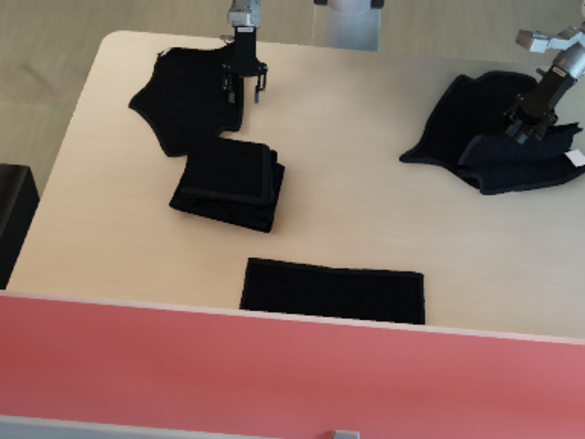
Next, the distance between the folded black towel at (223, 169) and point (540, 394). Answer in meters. 0.73 metres.
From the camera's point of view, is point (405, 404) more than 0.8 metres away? Yep.
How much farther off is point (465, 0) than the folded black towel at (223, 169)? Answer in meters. 1.69 metres.
